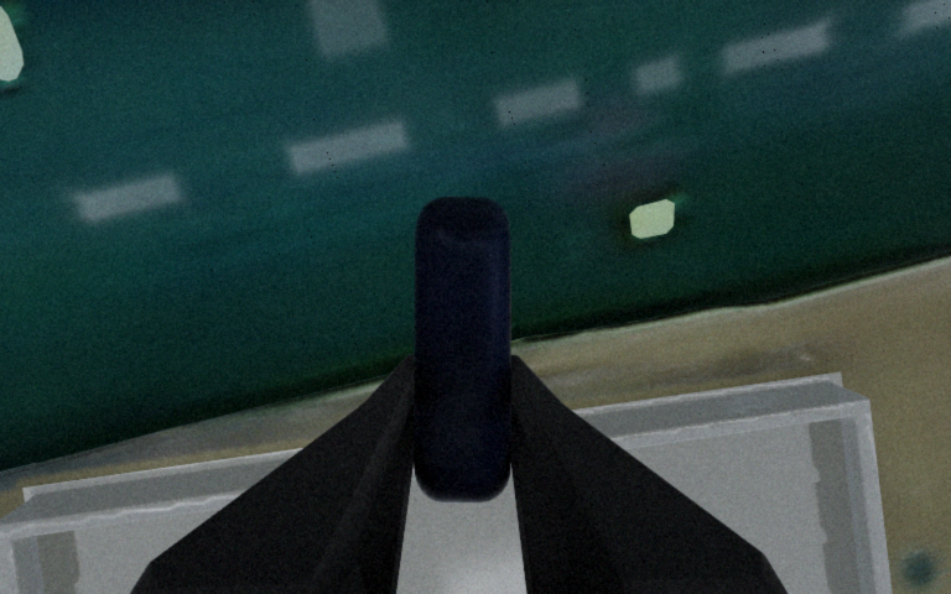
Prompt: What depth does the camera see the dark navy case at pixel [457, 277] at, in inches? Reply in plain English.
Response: The estimated depth of the dark navy case at pixel [457, 277] from the camera is 3.8 inches.

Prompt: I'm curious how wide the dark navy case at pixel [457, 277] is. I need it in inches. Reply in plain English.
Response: Width-wise, the dark navy case at pixel [457, 277] comes in at 1.0 inches.

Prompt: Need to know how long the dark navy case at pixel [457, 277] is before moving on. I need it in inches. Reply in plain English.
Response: The maximum extent of the dark navy case at pixel [457, 277] is roughly 3.3 inches.

